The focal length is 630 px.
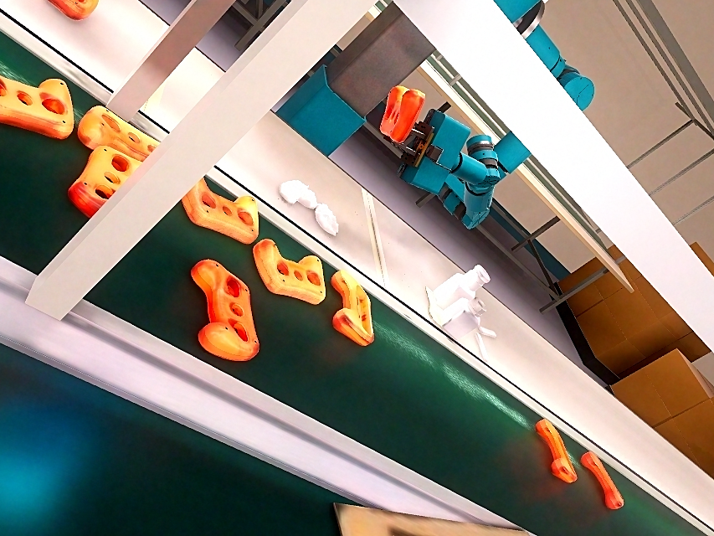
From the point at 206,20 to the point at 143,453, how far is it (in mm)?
579

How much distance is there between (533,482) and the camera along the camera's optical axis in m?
1.281

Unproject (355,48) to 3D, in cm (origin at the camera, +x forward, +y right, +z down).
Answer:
(151.0, -0.4, -52.7)

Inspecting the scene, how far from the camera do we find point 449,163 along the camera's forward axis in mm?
1219

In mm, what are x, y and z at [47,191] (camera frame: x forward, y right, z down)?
(739, -363, -90)

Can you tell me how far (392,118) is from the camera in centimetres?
110.2

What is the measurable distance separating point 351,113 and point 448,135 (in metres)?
0.427

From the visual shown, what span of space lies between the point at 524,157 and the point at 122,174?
1.068 m

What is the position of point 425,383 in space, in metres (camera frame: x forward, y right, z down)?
(1.182, 0.129, 0.218)

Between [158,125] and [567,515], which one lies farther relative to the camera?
[567,515]

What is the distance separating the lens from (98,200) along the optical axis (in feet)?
2.467

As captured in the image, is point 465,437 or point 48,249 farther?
point 465,437

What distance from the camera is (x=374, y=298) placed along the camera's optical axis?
124.1cm

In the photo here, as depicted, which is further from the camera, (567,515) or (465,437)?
(567,515)

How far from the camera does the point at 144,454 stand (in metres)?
0.620

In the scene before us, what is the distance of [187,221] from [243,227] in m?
0.093

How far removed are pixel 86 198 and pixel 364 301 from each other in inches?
21.37

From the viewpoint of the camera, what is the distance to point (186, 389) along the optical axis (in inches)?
27.65

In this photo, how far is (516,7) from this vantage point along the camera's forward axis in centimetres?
139.1

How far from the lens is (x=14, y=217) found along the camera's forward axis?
0.678m

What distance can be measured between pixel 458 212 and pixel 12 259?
116.1 cm

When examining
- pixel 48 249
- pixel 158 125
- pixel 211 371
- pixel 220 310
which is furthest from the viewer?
pixel 158 125

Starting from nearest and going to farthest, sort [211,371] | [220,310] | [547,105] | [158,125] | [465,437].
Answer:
[547,105] → [211,371] → [220,310] → [158,125] → [465,437]
